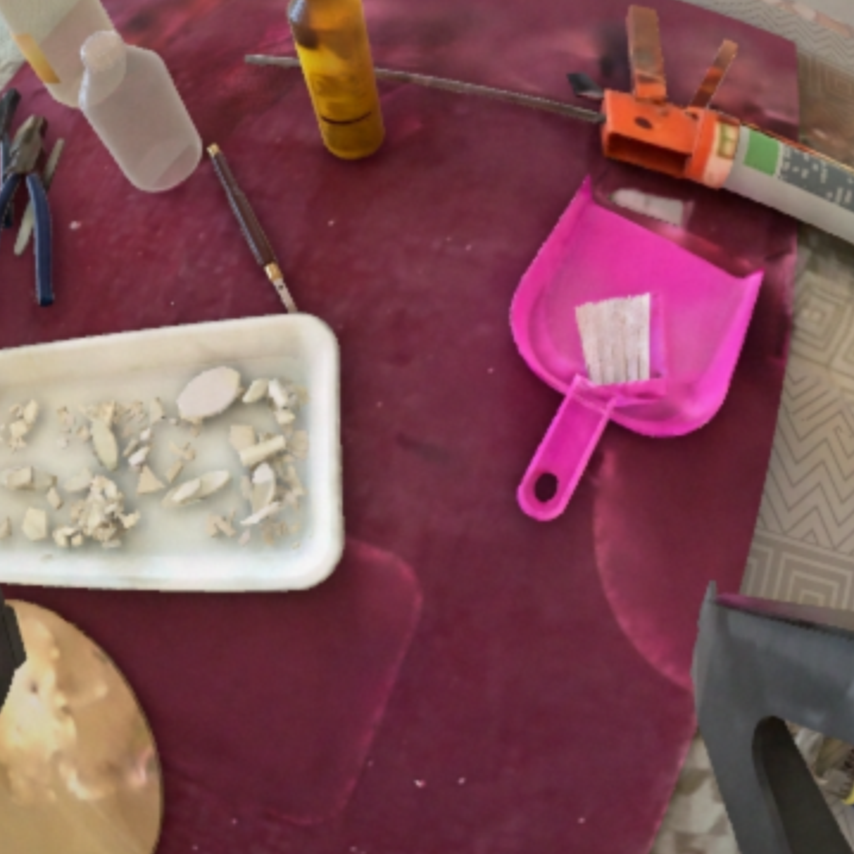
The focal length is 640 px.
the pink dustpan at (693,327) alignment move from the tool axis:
right: 6.3 inches; up: 1.0 inches
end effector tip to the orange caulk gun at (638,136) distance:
15.9 inches
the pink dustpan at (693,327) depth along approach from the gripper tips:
12.4 inches
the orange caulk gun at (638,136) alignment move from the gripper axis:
right: 5.2 inches; up: 6.0 inches
